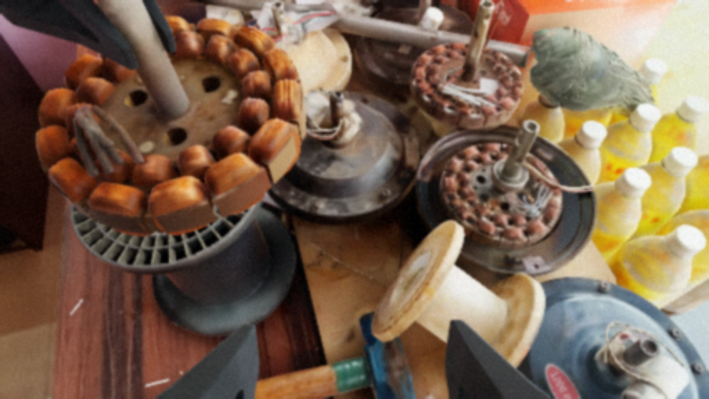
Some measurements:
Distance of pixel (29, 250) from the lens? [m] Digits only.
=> 1.373
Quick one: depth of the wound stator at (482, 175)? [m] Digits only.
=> 0.477
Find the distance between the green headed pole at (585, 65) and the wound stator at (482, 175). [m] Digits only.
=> 0.183
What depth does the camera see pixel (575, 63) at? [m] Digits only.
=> 0.518
